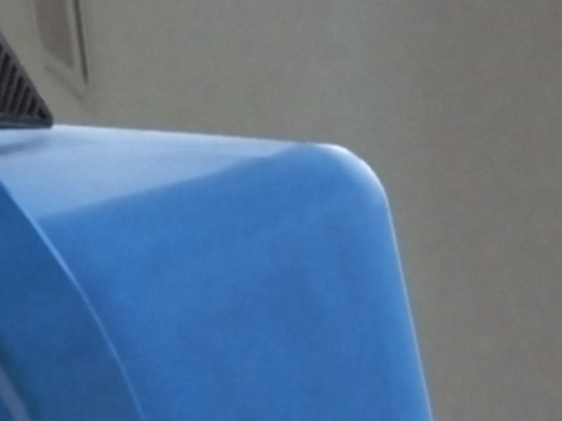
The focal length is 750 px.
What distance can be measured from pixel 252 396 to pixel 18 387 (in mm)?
43

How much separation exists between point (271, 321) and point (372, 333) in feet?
0.089

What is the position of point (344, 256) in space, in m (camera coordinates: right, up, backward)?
(0.011, -0.008, -0.125)

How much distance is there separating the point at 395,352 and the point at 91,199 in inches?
2.45

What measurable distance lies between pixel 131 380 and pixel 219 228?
0.027m

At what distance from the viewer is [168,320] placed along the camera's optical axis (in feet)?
0.319

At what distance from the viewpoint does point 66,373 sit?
0.244 feet

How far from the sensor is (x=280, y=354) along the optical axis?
11.4 centimetres

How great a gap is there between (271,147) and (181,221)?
33 mm

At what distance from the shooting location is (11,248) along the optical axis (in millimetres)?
76

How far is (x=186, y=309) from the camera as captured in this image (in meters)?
0.100

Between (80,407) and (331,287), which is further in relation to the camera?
(331,287)

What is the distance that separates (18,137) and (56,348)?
13.7 cm

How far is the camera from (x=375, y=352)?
13.3cm

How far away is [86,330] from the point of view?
75mm

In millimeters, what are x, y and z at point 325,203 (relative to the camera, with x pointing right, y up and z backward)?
(7, 1, -123)

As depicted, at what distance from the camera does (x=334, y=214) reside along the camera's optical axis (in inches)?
4.86

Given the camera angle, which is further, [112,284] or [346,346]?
[346,346]

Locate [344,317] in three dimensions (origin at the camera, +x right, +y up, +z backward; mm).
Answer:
(11, -18, -125)

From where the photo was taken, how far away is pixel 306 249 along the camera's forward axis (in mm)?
117
